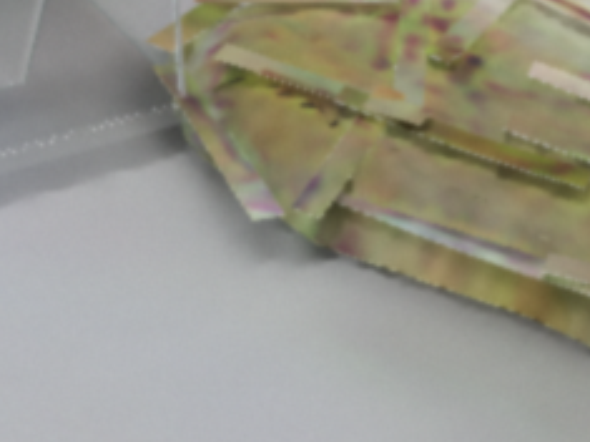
[INFO] lens-to-spot at 405,8 distance: 34.0 centimeters.
[INFO] the spot at 99,237 range from camera: 31.3 centimeters.
[INFO] distant one of the spot at 197,403, the spot at 438,16: The spot at 438,16.
[INFO] viewer distance to the spot at 166,259: 31.1 centimeters.
